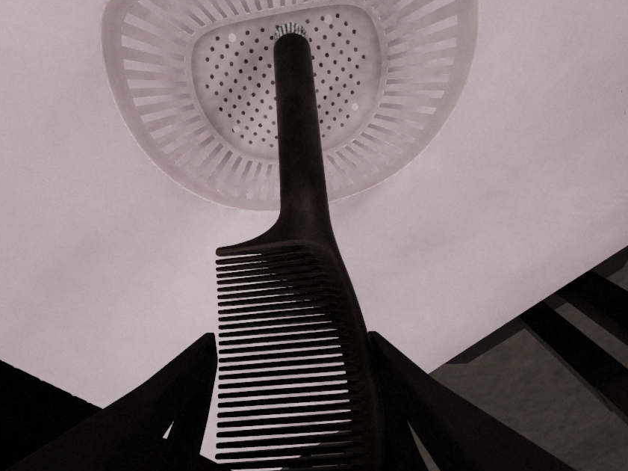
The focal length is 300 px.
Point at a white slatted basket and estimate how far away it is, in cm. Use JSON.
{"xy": [228, 31], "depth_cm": 17.9}
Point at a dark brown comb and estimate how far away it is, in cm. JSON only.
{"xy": [299, 242], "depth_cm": 10.7}
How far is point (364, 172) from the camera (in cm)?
14.7
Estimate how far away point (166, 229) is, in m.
0.233
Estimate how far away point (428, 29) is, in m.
0.189
